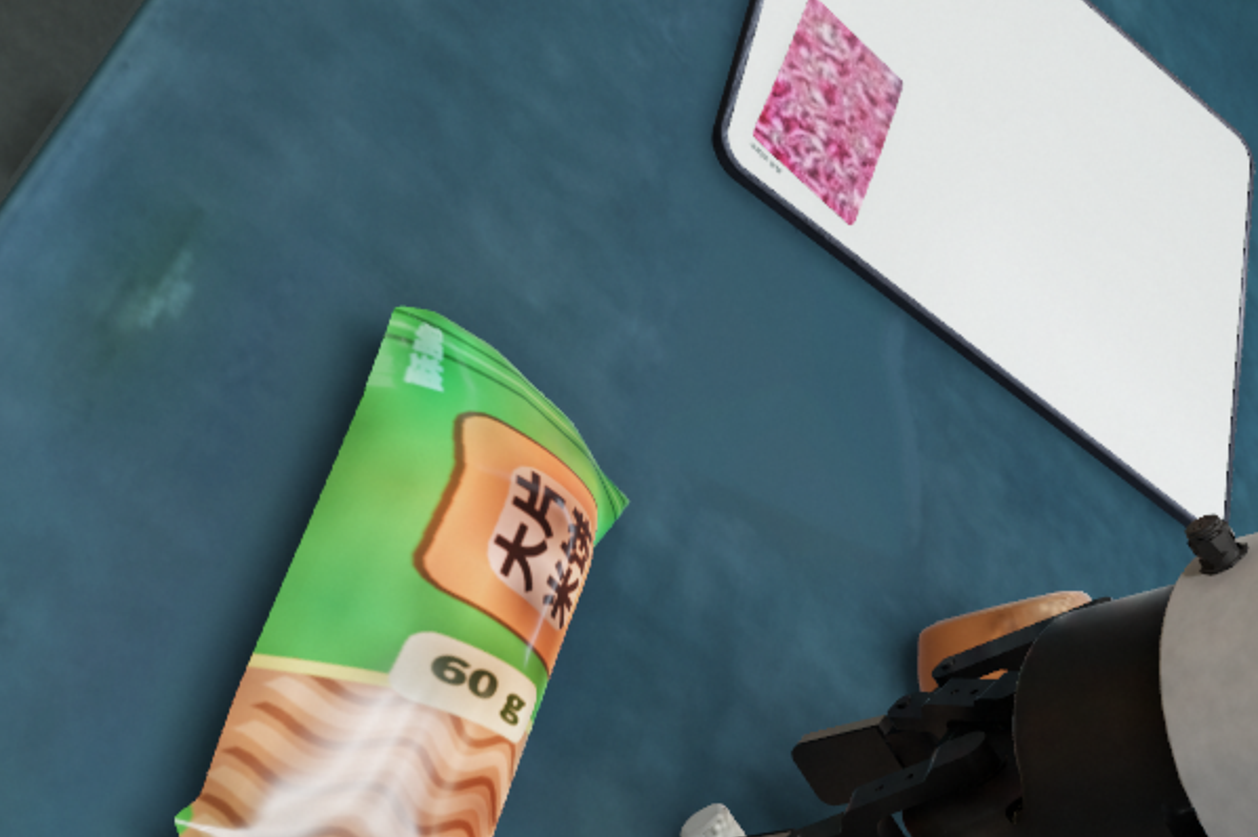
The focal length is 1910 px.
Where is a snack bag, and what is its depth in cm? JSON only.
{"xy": [337, 762], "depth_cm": 48.9}
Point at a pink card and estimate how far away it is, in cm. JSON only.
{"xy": [832, 125], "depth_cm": 73.8}
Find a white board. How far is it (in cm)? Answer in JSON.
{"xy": [1057, 141], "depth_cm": 82.7}
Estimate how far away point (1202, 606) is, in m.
0.418
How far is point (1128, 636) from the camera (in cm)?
44.1
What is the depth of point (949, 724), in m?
0.529
